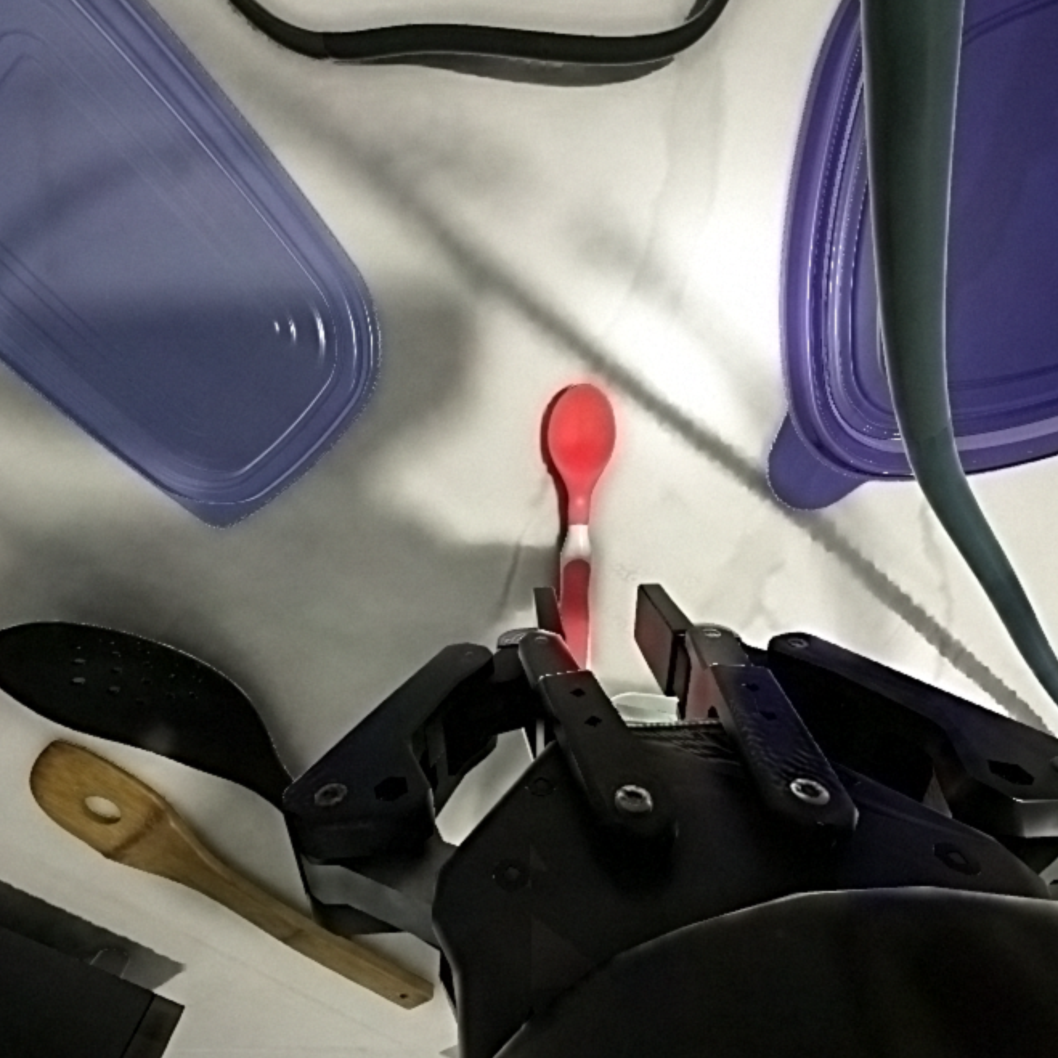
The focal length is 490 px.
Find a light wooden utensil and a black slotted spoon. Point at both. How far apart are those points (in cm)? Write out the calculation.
Light wooden utensil: pixel (61, 784), depth ~ 25.6 cm
Black slotted spoon: pixel (227, 748), depth ~ 24.4 cm
Offset across the image ~ 9.7 cm
Depth offset = 25.6 - 24.4 = 1.2 cm
Straight-line distance = sqrt(offset across the image**2 + depth offset**2) = sqrt(9.7**2 + 1.2**2) = 9.8 cm
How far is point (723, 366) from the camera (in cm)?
17.9
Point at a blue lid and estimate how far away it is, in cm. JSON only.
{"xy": [10, 103], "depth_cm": 14.0}
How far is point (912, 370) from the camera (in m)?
0.09
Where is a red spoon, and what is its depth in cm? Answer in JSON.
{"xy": [577, 424], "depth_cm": 18.4}
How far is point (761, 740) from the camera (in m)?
0.08
